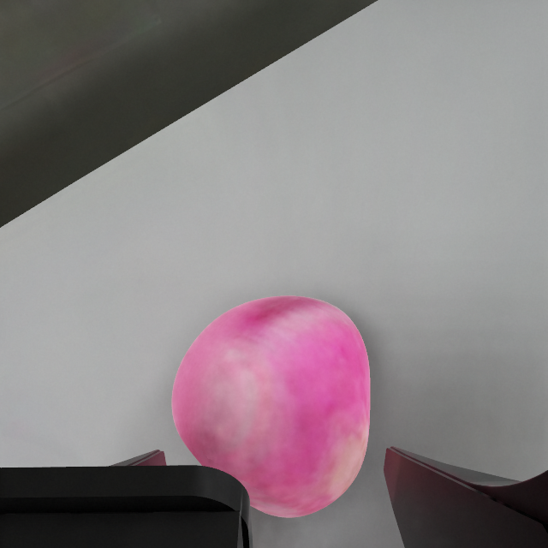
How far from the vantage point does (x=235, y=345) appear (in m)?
0.151

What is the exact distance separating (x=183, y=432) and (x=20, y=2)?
320 millimetres

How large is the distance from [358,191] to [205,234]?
3.11 inches

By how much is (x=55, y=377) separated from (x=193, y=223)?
9.4cm

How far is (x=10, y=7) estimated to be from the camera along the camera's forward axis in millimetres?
315

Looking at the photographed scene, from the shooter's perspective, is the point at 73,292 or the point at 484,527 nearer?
the point at 484,527

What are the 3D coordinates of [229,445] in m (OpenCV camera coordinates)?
(-0.013, 0.050, 0.137)

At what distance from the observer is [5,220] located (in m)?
0.491

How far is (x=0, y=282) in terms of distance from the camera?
0.725ft

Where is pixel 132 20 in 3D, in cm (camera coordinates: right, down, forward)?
(-11.6, -20.6, 38.1)

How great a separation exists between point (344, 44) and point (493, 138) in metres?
0.095

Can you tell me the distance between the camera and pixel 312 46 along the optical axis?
256 mm

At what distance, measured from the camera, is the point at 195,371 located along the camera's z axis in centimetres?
15.4

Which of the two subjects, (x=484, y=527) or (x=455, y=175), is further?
(x=455, y=175)

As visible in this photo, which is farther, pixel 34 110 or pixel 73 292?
pixel 34 110

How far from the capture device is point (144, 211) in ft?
0.756

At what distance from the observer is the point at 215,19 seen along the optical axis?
1.425 feet
